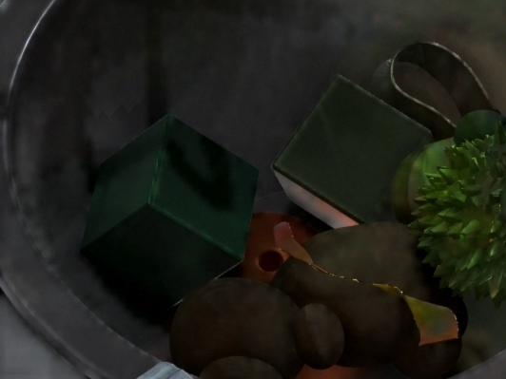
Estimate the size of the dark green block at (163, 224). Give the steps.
Actual span ≈ 4.0 cm
Edge pixels: (130, 282), (212, 141)
Span in the image = √((212 − 130)² + (282 − 141)²) = 163 px
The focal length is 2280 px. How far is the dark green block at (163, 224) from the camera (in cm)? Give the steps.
Distance from the camera = focal length × actual span / span in the image = 2280 × 4.0 / 163 = 56.0 cm
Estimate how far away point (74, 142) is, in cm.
56.6
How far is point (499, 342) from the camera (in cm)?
54.7
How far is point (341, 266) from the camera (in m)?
0.532
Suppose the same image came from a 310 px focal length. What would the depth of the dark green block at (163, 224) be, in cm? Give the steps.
Distance from the camera = focal length × actual span / span in the image = 310 × 4.0 / 163 = 7.6 cm
